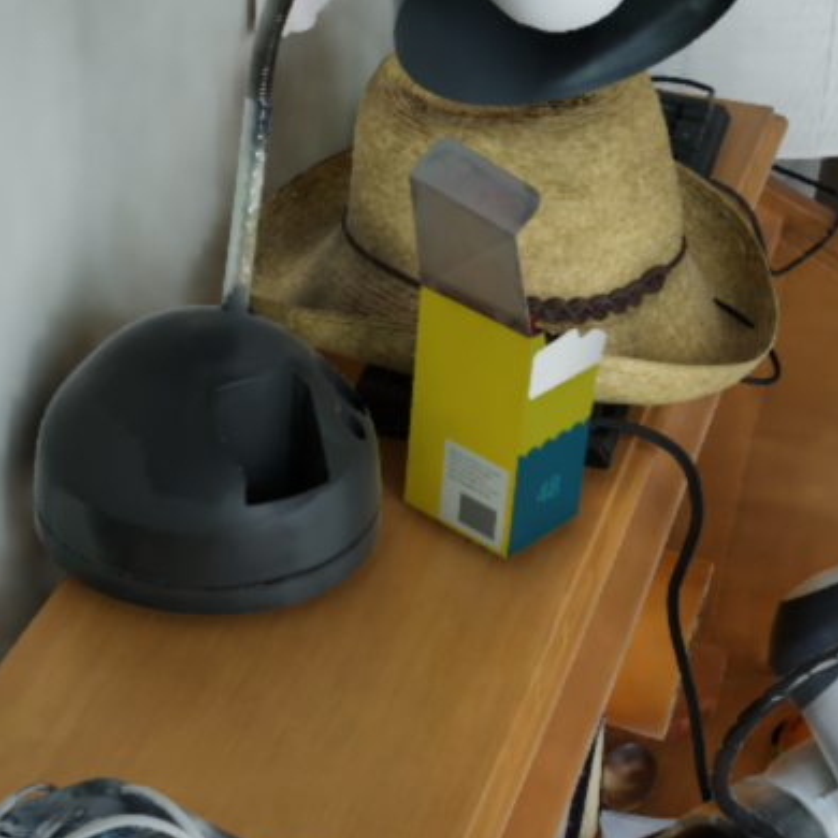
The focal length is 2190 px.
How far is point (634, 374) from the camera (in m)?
1.09
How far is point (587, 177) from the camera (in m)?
1.10
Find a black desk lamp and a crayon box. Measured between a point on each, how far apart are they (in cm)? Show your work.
Black desk lamp: at (185, 482), depth ≈ 95.2 cm
Crayon box: at (486, 482), depth ≈ 101.1 cm
Gap across the image ≈ 13.6 cm
Depth gap = 101.1 − 95.2 = 5.9 cm
Distance = √(gap across the image² + depth gap²) = √(13.6² + 5.9²) = 14.8 cm
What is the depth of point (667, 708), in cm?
136.6
